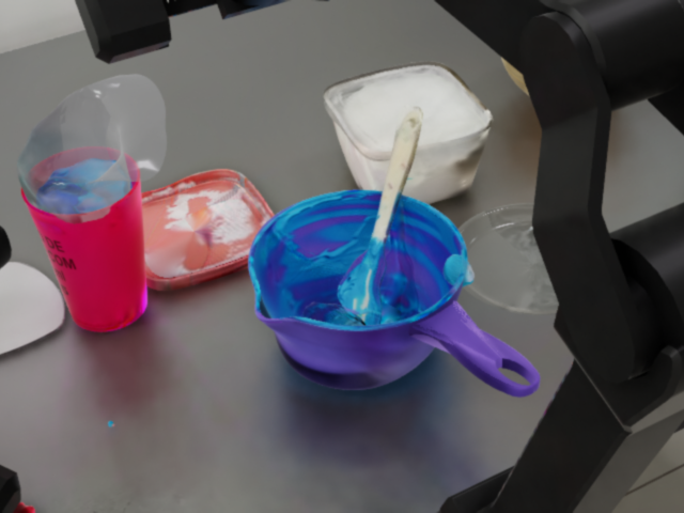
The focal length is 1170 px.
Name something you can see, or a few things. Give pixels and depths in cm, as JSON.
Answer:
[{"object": "pink plastic cup", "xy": [105, 267], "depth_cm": 89.0}, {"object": "spatula", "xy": [364, 300], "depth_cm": 89.5}, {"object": "piping bag", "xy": [81, 151], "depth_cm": 84.1}]

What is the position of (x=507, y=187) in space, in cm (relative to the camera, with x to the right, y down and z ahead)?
(15.1, -6.3, 106.5)

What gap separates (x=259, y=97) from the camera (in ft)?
3.95

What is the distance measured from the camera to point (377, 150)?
100.0cm

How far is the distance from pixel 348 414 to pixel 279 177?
309 millimetres

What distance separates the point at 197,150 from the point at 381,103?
0.19m

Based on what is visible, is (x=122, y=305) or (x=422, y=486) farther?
(x=122, y=305)

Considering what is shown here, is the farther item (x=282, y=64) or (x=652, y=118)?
(x=282, y=64)

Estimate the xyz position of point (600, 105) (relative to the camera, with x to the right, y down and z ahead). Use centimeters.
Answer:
(8.0, -4.7, 36.2)

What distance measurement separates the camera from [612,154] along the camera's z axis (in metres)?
1.10

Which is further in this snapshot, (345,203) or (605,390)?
(345,203)

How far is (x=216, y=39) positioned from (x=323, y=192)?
32.2 centimetres

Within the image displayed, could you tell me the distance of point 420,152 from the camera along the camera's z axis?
3.255 feet

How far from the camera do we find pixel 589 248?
0.36 m

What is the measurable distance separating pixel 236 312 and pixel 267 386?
0.293 ft

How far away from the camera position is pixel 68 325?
94.5 cm

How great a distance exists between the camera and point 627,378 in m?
0.37

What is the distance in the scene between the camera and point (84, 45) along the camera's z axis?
1305 millimetres
